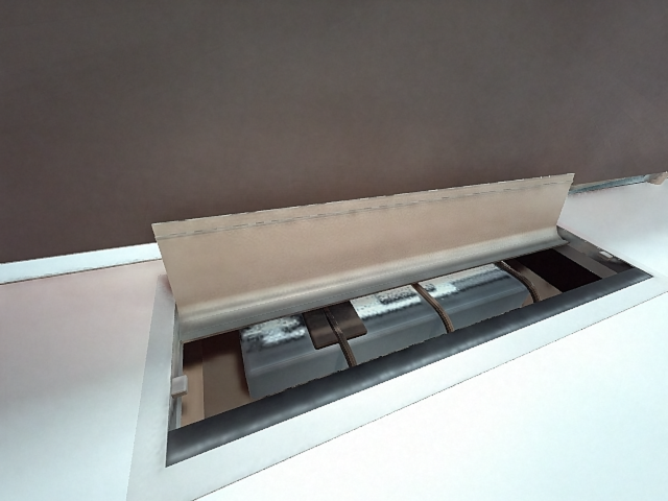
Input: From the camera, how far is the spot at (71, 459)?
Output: Estimated at 108 millimetres.
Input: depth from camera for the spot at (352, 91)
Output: About 178 millimetres from the camera.
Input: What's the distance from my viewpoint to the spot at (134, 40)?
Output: That's 128 millimetres.
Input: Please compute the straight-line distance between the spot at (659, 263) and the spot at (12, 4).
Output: About 467 millimetres apart.
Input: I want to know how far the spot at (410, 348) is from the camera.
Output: I'd estimate 161 millimetres.
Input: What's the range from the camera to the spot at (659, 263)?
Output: Roughly 253 millimetres.
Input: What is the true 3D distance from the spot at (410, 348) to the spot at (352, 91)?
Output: Estimated: 166 millimetres.
